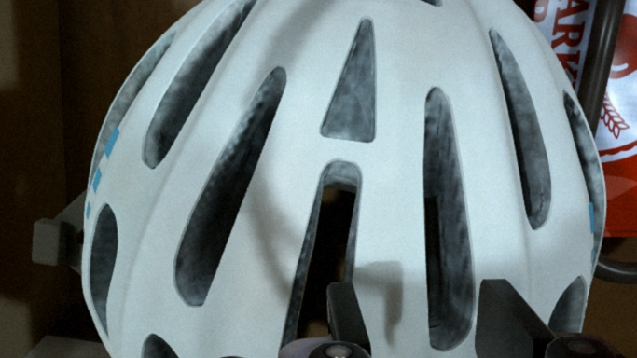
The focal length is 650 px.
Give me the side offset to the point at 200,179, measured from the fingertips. My estimate is 2.4 inches left.
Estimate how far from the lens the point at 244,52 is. It's roughly 7.8 inches from the lens.
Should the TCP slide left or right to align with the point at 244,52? Confirmed: left.
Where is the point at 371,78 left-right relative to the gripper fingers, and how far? 0.3 inches left or so.
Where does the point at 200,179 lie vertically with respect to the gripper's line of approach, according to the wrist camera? Nudge it 1.0 inches up.
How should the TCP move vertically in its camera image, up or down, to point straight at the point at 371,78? Go up to aim at the point at 371,78.
